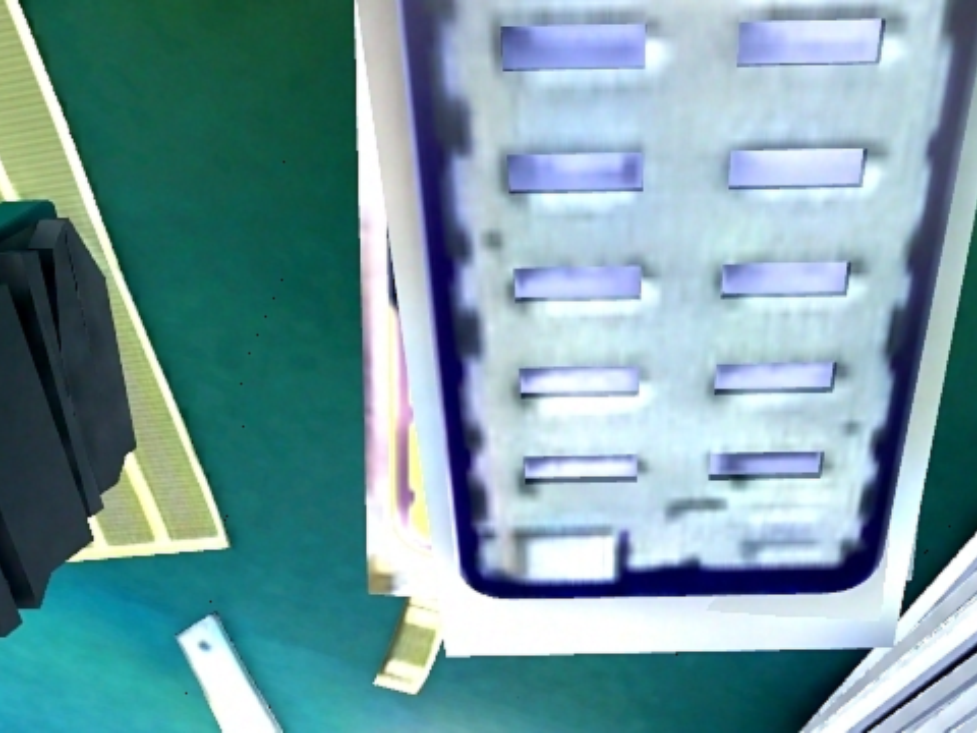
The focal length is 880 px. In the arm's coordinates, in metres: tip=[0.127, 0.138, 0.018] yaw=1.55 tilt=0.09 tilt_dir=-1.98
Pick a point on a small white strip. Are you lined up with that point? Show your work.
Small white strip: pixel (235, 691)
Spot straight below the gripper: (599, 180)
Gap right in the image ≈ -0.148 m
Gap up in the image ≈ -0.233 m
Image right, in the arm's axes = (cos(yaw), sin(yaw)) = (cos(1.55), sin(1.55)) = (0.021, 1.000)
Image up, in the arm's axes = (-sin(yaw), cos(yaw)) = (-1.000, 0.021)
Move = gap right * image right + gap up * image up = -0.148 * (0.021, 1.000) + (-0.233) * (-1.000, 0.021) = (0.230, -0.153) m
New position = tip + move = (0.127, 0.138) + (0.230, -0.153) = (0.357, -0.015) m
Distance to move = sqrt(0.230^2 + (-0.153)^2) = 0.276 m
Lined up (within 0.02 m)? 0.276 >= 0.02, so no
